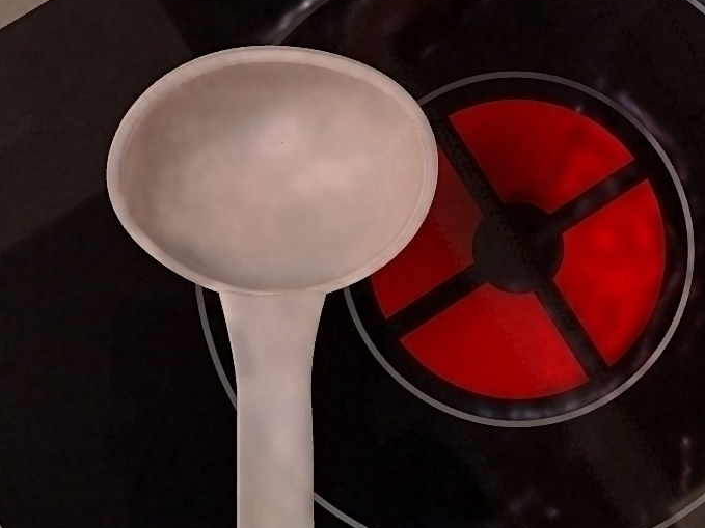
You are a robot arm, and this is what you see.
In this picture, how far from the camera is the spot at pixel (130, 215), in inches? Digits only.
5.5

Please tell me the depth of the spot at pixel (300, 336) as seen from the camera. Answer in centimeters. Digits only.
14.8

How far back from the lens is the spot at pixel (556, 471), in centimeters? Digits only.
19.7

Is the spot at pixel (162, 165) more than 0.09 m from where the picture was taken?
yes

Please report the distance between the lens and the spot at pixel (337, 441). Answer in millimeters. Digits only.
194

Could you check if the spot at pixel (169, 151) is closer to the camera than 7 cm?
no

